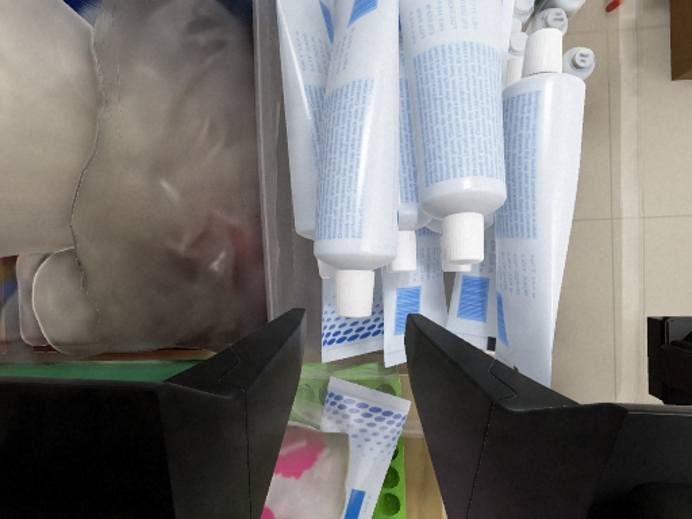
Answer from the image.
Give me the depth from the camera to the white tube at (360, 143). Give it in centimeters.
13.7 cm

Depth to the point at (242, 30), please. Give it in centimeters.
22.0 cm

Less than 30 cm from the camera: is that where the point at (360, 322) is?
yes

